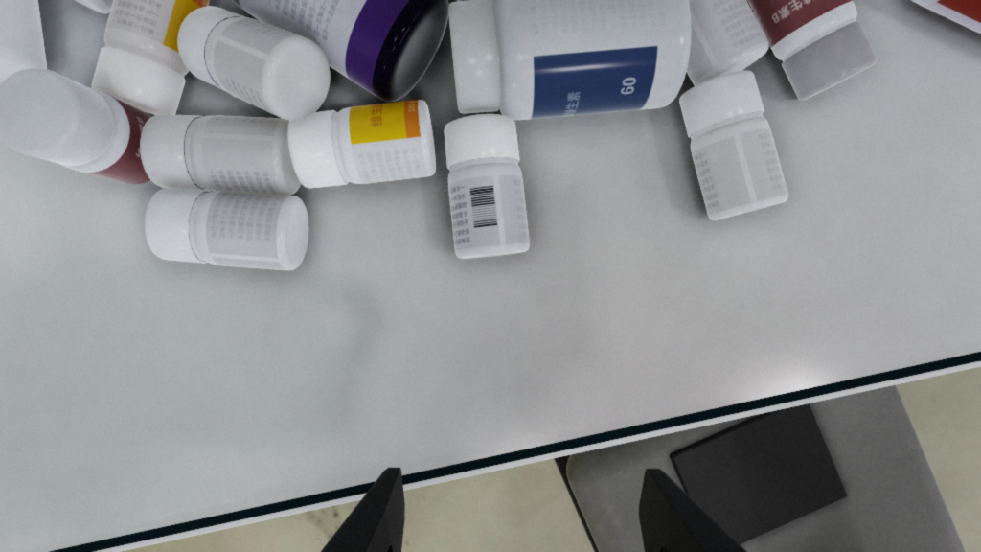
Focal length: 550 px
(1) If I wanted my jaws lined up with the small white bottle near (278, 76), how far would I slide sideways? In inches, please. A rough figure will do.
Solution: Around 3 in left.
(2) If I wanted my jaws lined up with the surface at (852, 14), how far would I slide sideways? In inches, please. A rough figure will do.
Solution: Around 5 in right.
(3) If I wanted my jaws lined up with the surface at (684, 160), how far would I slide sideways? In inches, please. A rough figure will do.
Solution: Around 3 in right.
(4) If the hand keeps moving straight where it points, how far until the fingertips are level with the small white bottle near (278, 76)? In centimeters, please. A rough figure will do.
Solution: 12 cm ahead.
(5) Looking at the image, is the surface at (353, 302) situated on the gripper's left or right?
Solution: The surface at (353, 302)? left.
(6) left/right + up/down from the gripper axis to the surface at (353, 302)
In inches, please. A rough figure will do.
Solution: Go 3 in left and 1 in down.
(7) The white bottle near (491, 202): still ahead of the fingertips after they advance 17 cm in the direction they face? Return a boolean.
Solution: false
